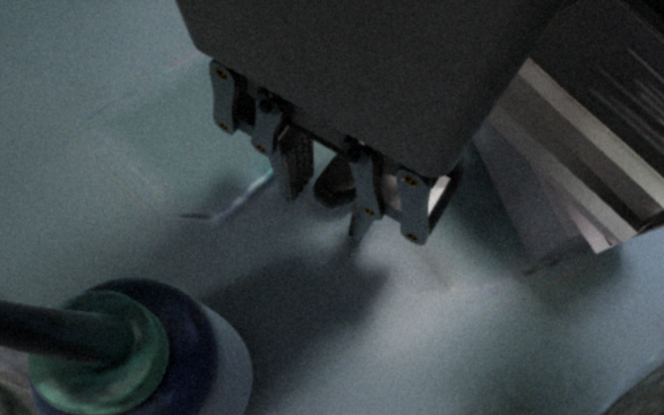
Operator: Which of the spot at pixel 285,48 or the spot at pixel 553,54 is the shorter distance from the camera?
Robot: The spot at pixel 285,48.
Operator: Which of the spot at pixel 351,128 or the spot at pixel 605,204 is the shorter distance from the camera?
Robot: The spot at pixel 351,128.
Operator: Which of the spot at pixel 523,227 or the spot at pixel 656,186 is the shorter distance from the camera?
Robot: The spot at pixel 656,186.
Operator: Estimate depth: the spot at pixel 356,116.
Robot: 12.7 cm.
